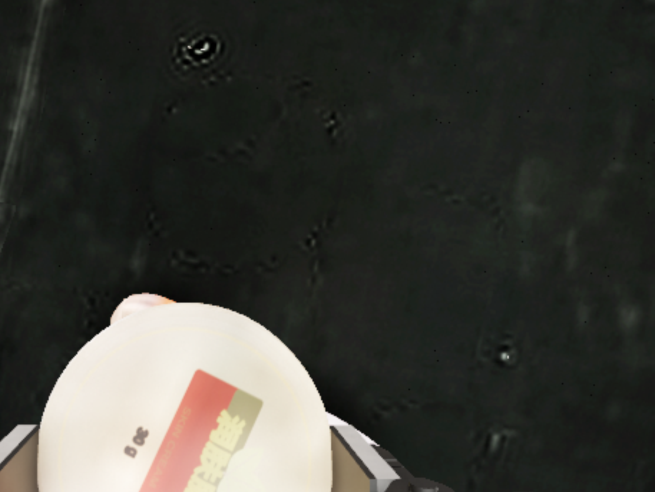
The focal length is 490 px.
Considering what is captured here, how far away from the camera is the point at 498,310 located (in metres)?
0.321

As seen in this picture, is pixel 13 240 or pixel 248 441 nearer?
pixel 248 441

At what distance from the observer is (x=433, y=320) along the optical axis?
1.020ft

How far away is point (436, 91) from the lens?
28.8cm

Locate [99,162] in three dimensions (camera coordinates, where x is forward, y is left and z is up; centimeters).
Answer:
(24.0, 12.3, 4.5)

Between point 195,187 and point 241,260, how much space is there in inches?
1.89

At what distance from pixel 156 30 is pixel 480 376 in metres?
0.266

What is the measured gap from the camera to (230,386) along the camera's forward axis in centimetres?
13.3

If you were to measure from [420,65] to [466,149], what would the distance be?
53 millimetres

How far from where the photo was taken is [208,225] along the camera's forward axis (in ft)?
0.864

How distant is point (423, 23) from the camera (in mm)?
279

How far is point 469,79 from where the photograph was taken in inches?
11.51

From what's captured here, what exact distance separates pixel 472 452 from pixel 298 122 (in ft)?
0.711

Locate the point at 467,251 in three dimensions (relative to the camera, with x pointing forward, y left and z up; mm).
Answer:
(310, -70, -1)

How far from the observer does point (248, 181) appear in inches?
10.47

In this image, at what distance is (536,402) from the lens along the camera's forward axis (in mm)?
338

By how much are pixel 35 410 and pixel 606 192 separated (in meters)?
0.343

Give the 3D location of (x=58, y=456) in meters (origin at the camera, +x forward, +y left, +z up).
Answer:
(0.121, 0.072, -0.055)

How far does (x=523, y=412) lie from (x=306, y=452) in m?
0.231
